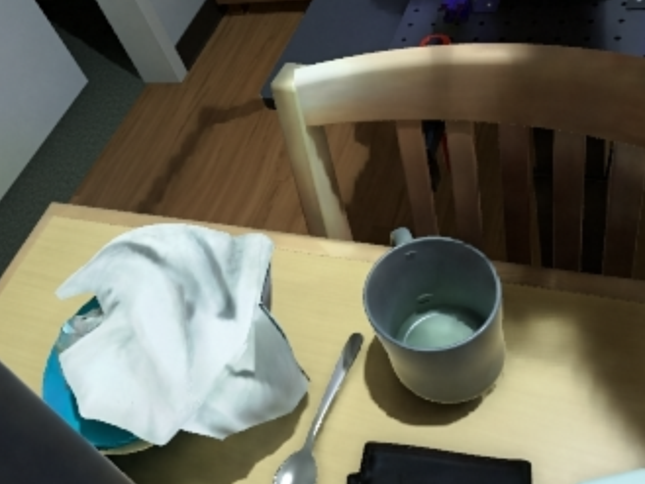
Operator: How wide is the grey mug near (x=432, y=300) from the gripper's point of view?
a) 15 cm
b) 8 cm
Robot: b)
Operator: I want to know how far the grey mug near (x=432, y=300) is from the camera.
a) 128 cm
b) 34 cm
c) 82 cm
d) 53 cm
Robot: d)
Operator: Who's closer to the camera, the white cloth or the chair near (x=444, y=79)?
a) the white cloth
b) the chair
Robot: a)
